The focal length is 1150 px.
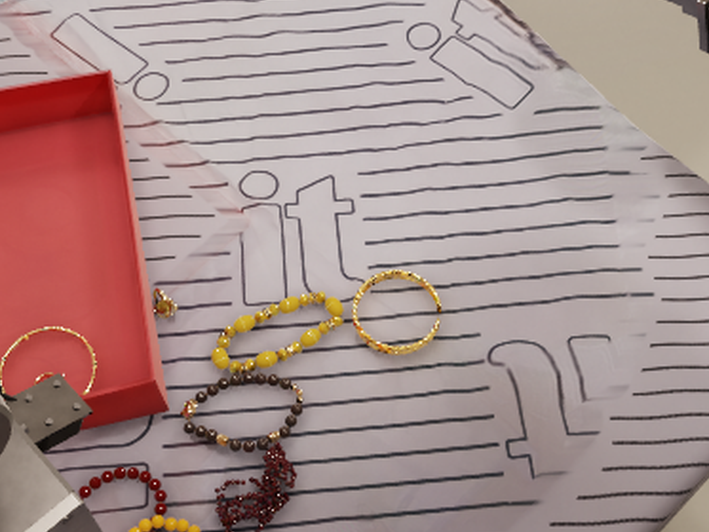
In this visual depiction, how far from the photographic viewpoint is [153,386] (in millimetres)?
691

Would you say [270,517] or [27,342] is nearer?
[270,517]

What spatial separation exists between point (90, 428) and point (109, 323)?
72 mm

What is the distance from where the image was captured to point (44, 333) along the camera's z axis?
0.754 metres

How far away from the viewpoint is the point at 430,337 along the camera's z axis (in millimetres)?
744

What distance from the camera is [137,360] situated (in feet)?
2.444

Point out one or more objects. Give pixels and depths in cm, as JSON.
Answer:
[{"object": "dark red bead strand", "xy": [274, 453], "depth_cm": 70.4}, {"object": "red bead bracelet", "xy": [132, 475], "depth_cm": 70.6}, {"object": "yellow oval bead bracelet", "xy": [291, 304], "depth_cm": 75.9}, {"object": "dark brown bead bracelet", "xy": [238, 445], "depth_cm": 70.8}, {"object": "gold cuff bracelet", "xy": [362, 333], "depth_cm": 74.5}]

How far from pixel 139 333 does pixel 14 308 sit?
0.086 m

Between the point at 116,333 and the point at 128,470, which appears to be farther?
the point at 116,333

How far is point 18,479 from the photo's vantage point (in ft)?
1.492

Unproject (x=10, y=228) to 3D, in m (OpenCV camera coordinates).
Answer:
(-0.236, -0.026, 0.792)

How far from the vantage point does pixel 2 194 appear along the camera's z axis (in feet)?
2.643

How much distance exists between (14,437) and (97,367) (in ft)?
0.923

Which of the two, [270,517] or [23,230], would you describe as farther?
[23,230]

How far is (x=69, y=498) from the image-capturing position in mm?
452

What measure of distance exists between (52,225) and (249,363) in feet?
0.578

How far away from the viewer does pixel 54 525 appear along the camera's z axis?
1.467ft

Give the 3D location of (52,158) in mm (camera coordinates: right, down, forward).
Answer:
(-215, -76, 820)
